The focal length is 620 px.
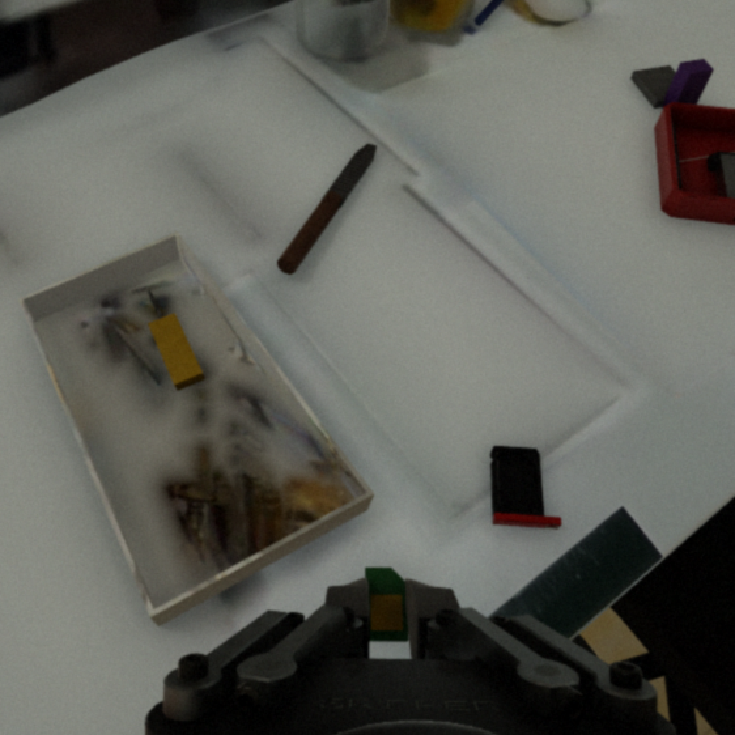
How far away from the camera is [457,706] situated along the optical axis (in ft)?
0.370

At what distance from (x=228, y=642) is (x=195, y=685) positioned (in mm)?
19

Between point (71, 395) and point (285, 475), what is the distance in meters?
0.110

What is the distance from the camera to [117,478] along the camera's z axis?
265 millimetres

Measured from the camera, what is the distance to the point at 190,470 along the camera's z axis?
0.268 meters

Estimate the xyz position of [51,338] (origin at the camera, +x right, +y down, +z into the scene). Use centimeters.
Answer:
(-15.9, -1.3, 30.4)

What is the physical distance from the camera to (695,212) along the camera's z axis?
0.350m

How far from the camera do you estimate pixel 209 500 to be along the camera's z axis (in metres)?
0.260

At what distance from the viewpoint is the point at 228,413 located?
0.283m

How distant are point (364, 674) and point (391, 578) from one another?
99 millimetres

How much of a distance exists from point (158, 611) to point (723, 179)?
0.365 metres

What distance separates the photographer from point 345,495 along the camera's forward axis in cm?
26.3

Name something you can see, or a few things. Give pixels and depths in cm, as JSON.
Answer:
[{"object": "sim tray", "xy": [508, 493], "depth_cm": 26.5}, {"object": "tool box", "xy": [211, 526], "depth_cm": 25.4}, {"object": "cup", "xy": [343, 28], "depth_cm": 41.9}, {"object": "file", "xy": [293, 251], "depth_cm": 32.1}]

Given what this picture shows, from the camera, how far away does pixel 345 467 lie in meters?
0.253

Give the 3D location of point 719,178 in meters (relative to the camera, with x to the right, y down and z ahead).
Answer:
(0.200, -0.108, 0.364)
